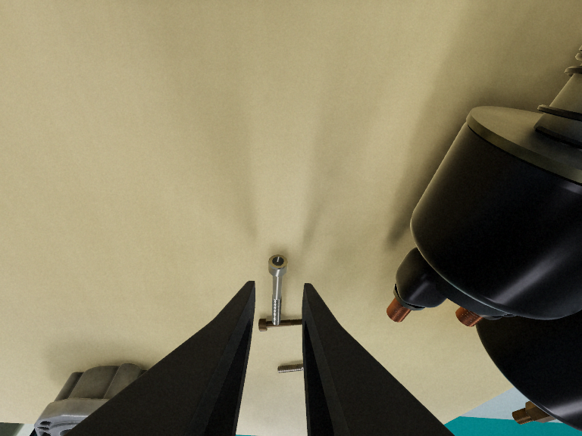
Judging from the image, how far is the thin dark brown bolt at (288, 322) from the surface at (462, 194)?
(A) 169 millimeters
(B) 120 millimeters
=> (B)
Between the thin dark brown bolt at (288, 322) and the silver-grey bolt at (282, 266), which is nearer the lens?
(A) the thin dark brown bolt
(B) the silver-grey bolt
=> (B)
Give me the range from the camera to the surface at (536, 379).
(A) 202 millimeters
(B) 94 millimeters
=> (B)
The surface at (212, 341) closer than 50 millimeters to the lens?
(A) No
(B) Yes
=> (A)
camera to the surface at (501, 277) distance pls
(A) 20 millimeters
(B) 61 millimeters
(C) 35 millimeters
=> (B)
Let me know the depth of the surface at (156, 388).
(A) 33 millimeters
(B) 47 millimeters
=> (B)
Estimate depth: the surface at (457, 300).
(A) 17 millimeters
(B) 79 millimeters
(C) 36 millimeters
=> (B)
